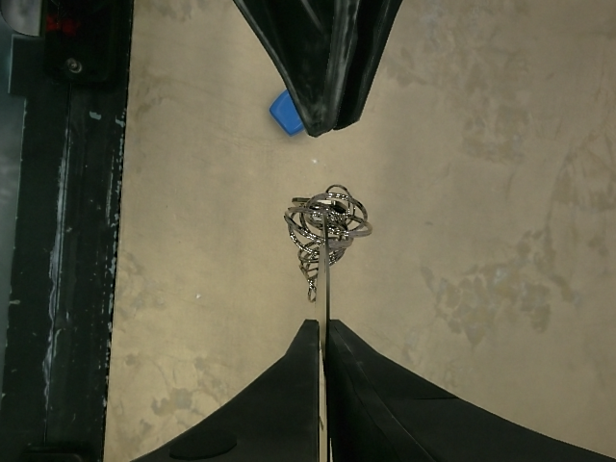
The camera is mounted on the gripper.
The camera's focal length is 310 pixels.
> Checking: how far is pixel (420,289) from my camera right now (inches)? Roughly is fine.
Around 15 inches
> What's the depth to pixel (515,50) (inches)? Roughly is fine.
Around 15 inches
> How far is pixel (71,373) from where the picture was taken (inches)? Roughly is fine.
Around 14 inches
